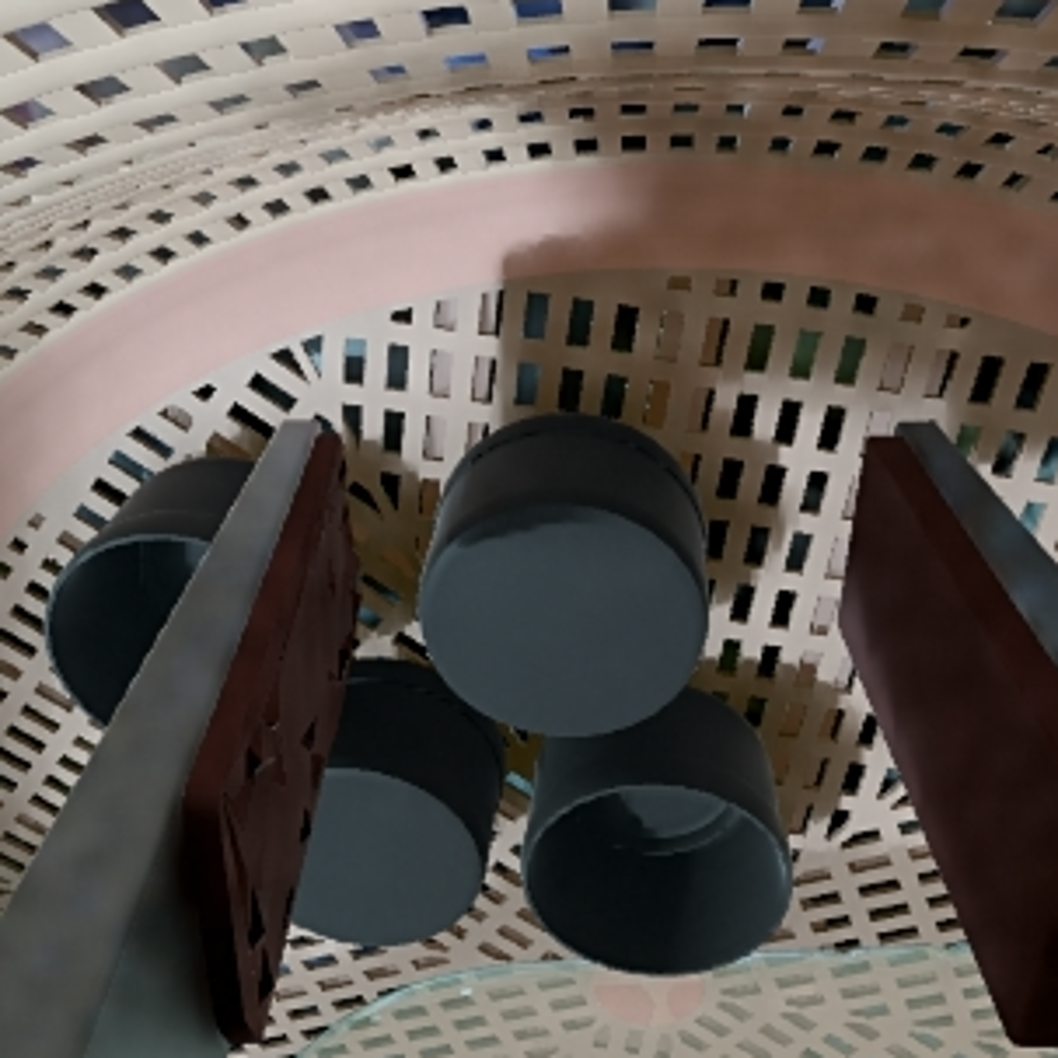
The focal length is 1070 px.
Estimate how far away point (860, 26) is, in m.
0.060
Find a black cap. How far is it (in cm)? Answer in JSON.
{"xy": [553, 529], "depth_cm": 11.1}
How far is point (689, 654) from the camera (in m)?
0.116
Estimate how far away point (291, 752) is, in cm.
7.4
